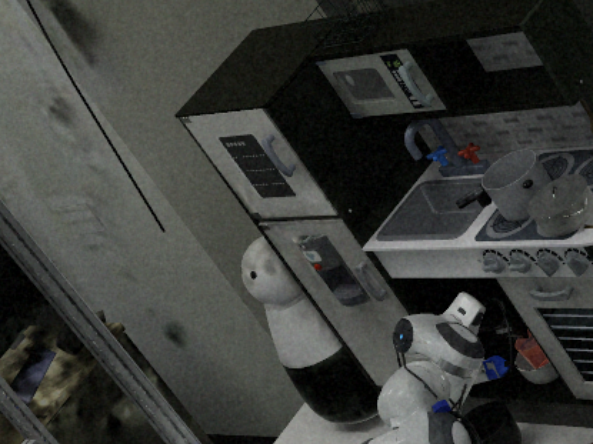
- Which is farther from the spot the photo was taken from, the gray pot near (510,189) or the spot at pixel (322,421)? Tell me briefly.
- Probably the spot at pixel (322,421).
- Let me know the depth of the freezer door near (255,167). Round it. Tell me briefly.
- Roughly 13 ft.
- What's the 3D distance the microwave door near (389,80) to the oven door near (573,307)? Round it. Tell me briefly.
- Roughly 2 ft in a straight line.
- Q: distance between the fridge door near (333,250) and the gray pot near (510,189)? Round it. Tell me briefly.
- Roughly 2 ft in a straight line.
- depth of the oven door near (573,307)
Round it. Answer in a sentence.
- I'd estimate 12 ft.
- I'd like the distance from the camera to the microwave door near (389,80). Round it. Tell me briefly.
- Close to 12 ft.
